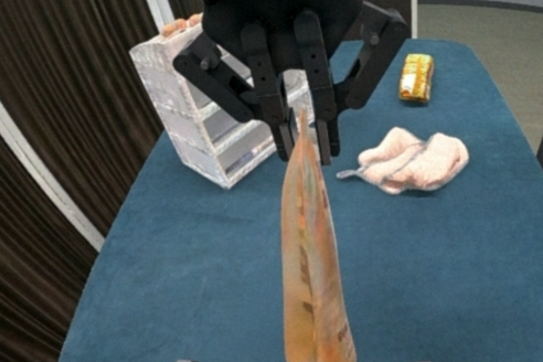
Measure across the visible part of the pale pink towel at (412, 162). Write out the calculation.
Real span: about 15.3 cm
Edges: (359, 155), (461, 170)
Span in pixels = sqrt((461 - 359)^2 + (170 - 155)^2) = 103 px
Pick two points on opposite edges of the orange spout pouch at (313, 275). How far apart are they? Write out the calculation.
Real span: about 3.2 cm
Edges: (282, 281), (339, 271)
Span in pixels = sqrt((339 - 282)^2 + (281 - 271)^2) = 58 px
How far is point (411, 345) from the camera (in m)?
0.345
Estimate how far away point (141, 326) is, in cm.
40.2
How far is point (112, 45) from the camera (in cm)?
80.5
